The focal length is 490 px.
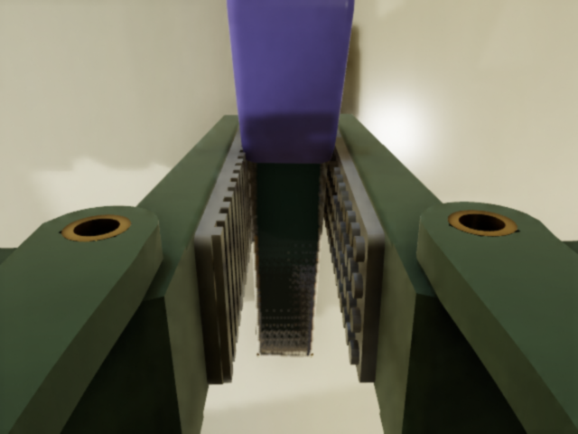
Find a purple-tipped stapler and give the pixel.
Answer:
(272, 63)

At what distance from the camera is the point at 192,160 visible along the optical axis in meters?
0.081

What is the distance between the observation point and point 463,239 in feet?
0.135

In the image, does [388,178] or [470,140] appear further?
[470,140]

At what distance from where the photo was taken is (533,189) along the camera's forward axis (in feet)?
0.459

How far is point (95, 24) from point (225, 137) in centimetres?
5.5

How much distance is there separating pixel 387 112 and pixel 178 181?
7.7cm

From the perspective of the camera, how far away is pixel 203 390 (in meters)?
0.060

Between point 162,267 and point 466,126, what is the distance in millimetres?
110

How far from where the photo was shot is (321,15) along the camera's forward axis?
7.4cm

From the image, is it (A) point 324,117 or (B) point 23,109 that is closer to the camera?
(A) point 324,117

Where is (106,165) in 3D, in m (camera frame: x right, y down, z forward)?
(-0.051, -0.014, 0.134)

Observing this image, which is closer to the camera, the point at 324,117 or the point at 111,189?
the point at 324,117

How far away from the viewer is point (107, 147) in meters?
0.133

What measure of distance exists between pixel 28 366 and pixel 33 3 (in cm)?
12.1

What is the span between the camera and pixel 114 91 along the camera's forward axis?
5.02 inches

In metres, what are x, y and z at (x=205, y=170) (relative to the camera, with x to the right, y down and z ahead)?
(-0.013, -0.007, 0.076)

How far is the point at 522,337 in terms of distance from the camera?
0.094 ft
